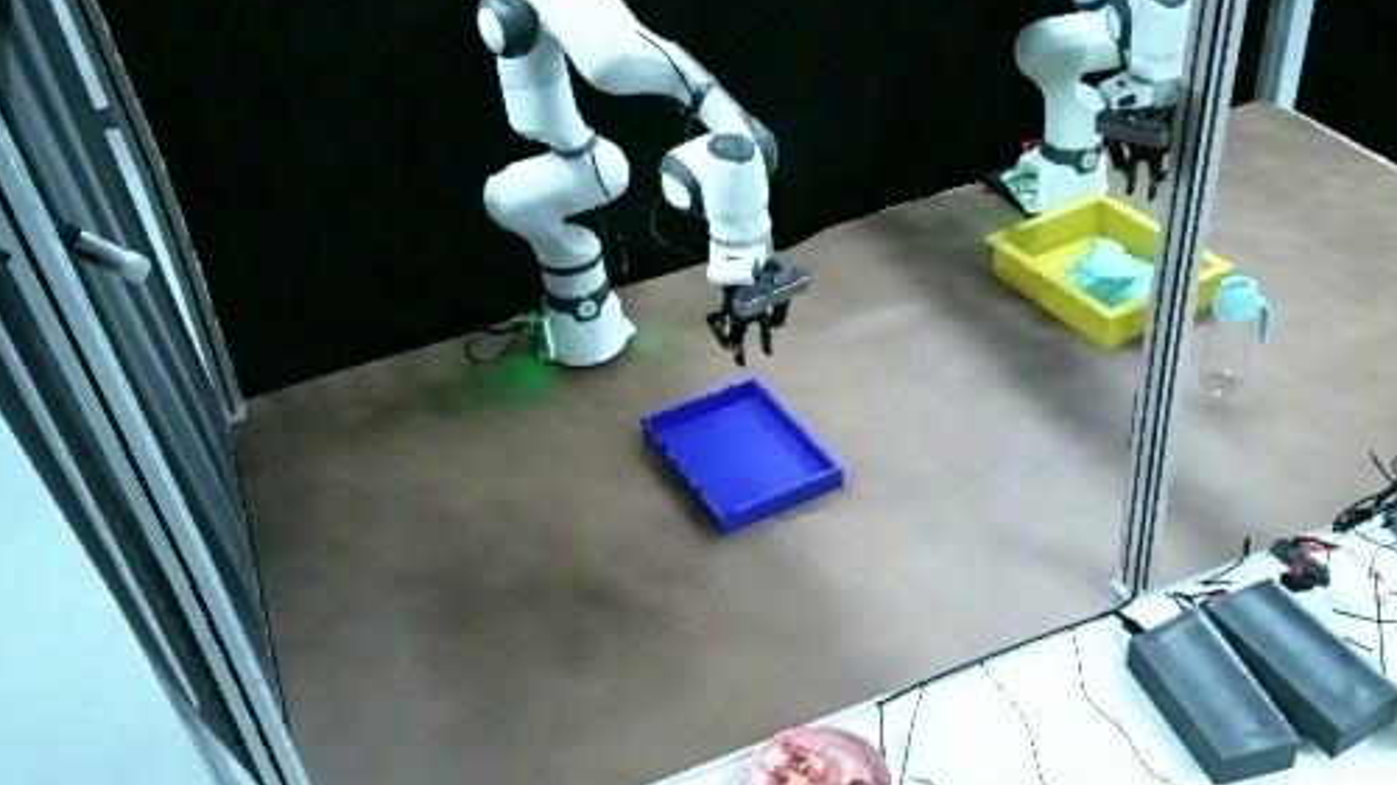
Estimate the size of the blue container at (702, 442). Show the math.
Physical span ~ 23.5 cm
Opposite edges: (676, 480), (804, 427)
Span in pixels = sqrt((804 - 676)**2 + (480 - 427)**2) = 139 px
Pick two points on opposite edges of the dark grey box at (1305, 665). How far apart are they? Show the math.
Physical span ~ 25.2 cm
Opposite edges: (1229, 593), (1374, 731)
Span in pixels = sqrt((1374 - 1229)**2 + (731 - 593)**2) = 200 px
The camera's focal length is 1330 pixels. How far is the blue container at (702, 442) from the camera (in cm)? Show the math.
Distance = focal length * physical span / span in pixels = 1330 * 23.5 / 139 = 224.9 cm
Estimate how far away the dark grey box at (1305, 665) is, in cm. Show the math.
Distance = focal length * physical span / span in pixels = 1330 * 25.2 / 200 = 167.6 cm
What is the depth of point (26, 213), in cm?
109.6
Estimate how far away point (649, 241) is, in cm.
267.3
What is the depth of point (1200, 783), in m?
1.68
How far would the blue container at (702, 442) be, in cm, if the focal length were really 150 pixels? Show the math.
Distance = focal length * physical span / span in pixels = 150 * 23.5 / 139 = 25.4 cm
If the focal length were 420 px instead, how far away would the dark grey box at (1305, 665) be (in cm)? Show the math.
Distance = focal length * physical span / span in pixels = 420 * 25.2 / 200 = 52.9 cm
